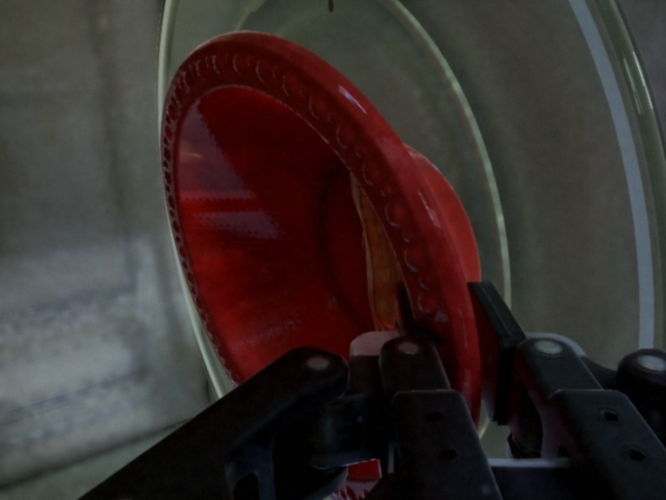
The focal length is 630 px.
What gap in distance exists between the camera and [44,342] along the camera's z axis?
455 millimetres

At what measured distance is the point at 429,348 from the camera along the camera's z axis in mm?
126

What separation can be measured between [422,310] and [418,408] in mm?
40

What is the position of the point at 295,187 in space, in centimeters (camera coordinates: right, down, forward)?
(-1.4, -2.4, 23.8)

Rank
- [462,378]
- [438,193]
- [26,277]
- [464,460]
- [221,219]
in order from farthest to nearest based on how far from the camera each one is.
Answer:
[26,277] > [221,219] > [438,193] > [462,378] > [464,460]

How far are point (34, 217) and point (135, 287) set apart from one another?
0.09 metres

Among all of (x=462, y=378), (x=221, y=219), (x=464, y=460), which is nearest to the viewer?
(x=464, y=460)

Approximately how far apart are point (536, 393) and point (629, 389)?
20mm

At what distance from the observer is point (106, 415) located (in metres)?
0.49

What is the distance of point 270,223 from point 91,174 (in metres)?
0.26

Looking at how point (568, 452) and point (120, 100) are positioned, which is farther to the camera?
point (120, 100)

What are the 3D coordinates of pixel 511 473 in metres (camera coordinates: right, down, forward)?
(0.027, 0.034, 0.096)

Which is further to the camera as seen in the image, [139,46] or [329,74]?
[139,46]

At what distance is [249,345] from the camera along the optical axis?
24.2 cm

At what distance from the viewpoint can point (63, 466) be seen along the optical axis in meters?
0.48

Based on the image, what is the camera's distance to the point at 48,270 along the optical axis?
1.473 ft

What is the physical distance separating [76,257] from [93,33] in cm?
15.8

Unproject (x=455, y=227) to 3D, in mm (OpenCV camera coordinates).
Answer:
(35, -6, 179)

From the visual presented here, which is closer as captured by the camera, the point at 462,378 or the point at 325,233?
the point at 462,378

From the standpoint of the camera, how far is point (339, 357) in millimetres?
123

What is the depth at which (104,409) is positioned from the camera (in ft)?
1.60

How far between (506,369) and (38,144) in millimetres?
389

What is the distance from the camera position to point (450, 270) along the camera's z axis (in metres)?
0.13
